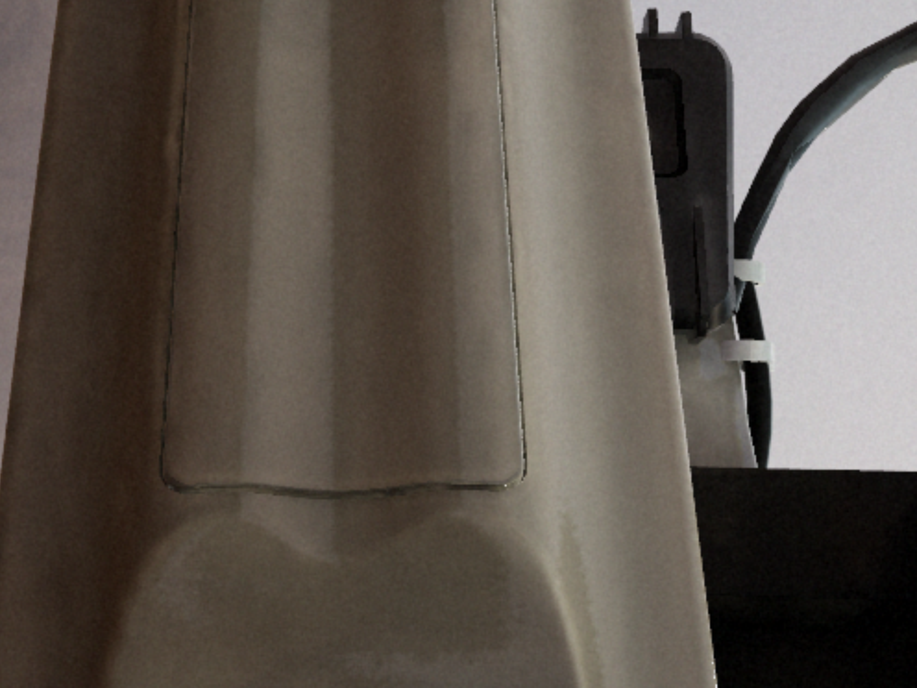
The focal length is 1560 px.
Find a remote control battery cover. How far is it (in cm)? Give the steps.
Pixel: (370, 322)
Edges: (183, 161), (504, 161)
Apparent size = 504 - 183 = 321 px
Physical size ≈ 2.3 cm
Depth = focal length * physical size / apparent size = 1560 * 2.3 / 321 = 11.2 cm
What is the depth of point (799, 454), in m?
0.710
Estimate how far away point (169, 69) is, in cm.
12.0
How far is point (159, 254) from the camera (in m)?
0.111
